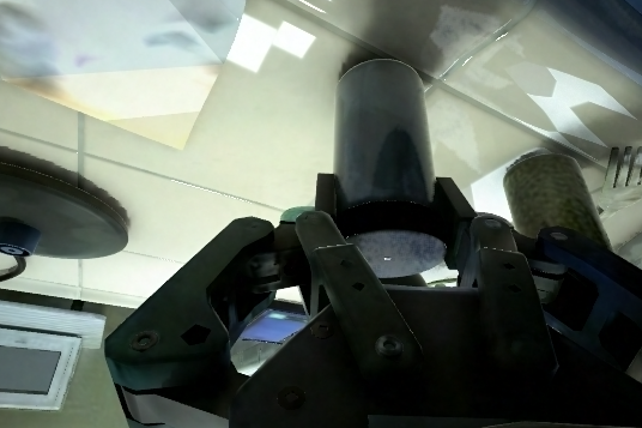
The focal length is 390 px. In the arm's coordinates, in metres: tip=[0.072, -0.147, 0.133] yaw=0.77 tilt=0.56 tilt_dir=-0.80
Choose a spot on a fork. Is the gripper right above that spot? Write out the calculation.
Fork: at (619, 191)
Going straight down, the gripper lands at: (376, 101)
Gap right in the image ≈ 0.157 m
Gap up in the image ≈ -0.055 m
Image right, in the arm's axes = (cos(yaw), sin(yaw)) = (cos(0.77), sin(0.77)) = (0.718, 0.696)
Image up, in the arm's axes = (-sin(yaw), cos(yaw)) = (-0.696, 0.718)
Move = gap right * image right + gap up * image up = 0.157 * (0.718, 0.696) + (-0.055) * (-0.696, 0.718) = (0.151, 0.070) m
New position = tip + move = (0.072, -0.147) + (0.151, 0.070) = (0.223, -0.077) m
Distance to move = sqrt(0.151^2 + 0.070^2) = 0.166 m
Lined up (within 0.02 m)? 0.166 >= 0.02, so no
